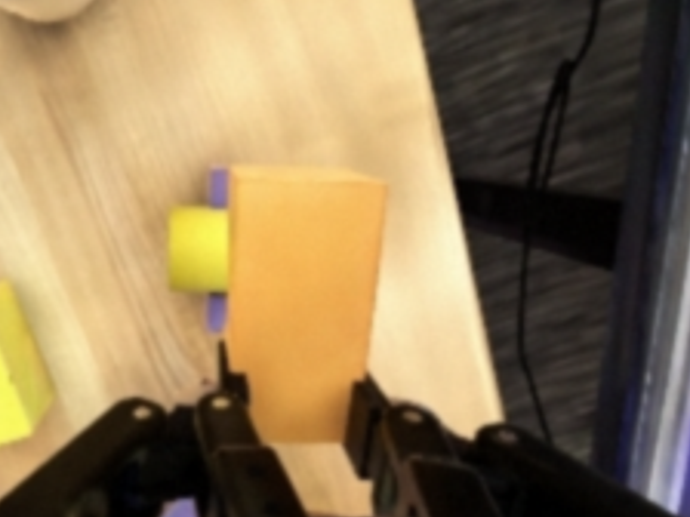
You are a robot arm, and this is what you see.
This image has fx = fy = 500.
The distance from the camera to point (177, 195) is 24.1 centimeters.
The range from the camera to the orange arch block at (306, 336) is 13.8 centimeters.
As far as I can tell, point (599, 306) is 157.1 centimeters from the camera.
